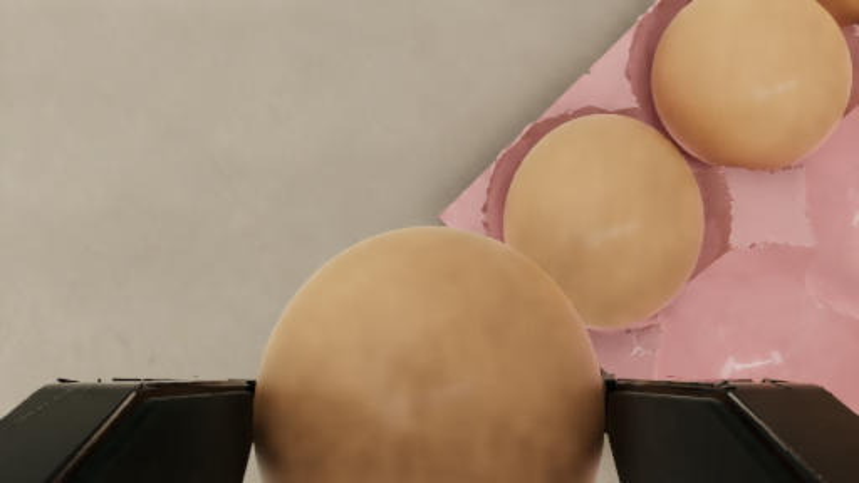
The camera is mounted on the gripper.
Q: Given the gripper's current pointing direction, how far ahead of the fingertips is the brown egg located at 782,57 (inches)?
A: 2.6 inches
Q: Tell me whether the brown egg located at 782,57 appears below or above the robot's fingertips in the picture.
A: above
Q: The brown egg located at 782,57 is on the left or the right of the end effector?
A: right
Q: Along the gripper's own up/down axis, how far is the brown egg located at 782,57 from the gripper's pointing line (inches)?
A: 1.5 inches up
